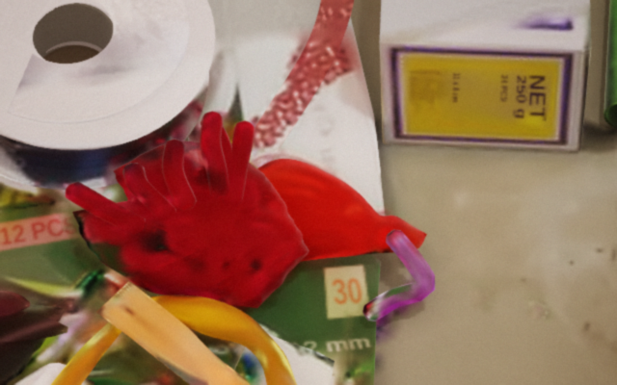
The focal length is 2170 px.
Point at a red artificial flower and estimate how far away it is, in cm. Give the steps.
Position in the image: (215, 228)
Opposite edges: (115, 271), (274, 188)
Apparent size = sqrt((274 - 115)^2 + (271 - 188)^2) = 179 px
Physical size ≈ 6.9 cm
Distance from the camera = focal length * physical size / apparent size = 2170 * 6.9 / 179 = 83.6 cm
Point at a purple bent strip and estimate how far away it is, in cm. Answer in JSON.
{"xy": [426, 273], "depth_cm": 82.3}
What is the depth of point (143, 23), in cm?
87.8
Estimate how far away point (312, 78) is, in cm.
90.2
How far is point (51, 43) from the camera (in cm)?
90.0
